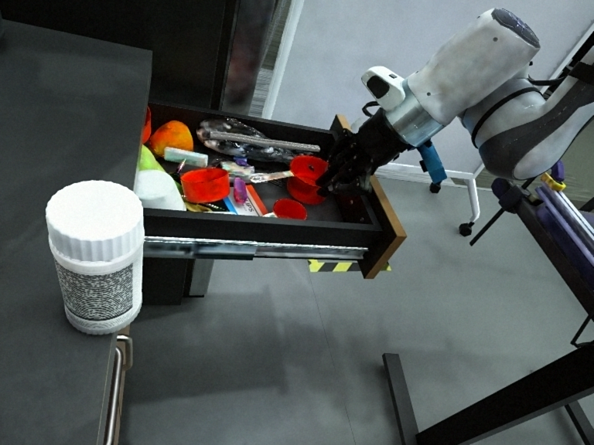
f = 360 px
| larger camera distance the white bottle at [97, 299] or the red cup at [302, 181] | red cup |
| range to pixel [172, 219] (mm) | 461 |
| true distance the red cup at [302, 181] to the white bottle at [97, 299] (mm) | 438 |
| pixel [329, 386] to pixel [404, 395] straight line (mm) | 250 |
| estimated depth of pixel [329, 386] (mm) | 1189 |
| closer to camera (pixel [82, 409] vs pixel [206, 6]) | pixel [82, 409] |
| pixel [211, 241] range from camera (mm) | 501 |
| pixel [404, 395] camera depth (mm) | 1179 |
